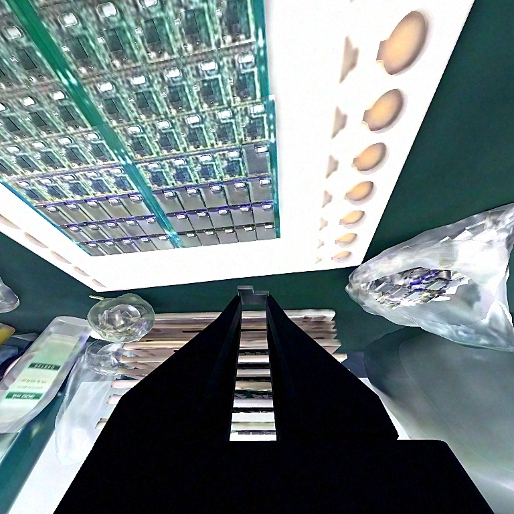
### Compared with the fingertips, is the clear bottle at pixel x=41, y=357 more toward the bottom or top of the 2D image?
The clear bottle at pixel x=41, y=357 is closer to the bottom edge than the fingertips.

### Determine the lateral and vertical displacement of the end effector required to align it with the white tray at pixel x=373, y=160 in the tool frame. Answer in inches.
The gripper should go 3.7in to the right and 3.2in up.

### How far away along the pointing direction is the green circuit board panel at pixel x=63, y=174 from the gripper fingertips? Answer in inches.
Around 2.3in to go.

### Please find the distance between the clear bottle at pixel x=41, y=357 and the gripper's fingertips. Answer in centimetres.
44.6cm from the fingertips.

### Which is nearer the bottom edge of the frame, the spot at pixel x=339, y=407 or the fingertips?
The spot at pixel x=339, y=407 is nearer the bottom of the frame than the fingertips.

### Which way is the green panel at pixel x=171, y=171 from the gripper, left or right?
Left!

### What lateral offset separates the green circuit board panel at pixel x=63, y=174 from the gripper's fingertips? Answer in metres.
It comes to 0.144m to the left.

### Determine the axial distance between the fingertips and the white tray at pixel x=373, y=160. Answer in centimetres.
Around 6.8cm forward.

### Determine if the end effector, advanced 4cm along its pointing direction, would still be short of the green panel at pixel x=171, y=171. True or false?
true

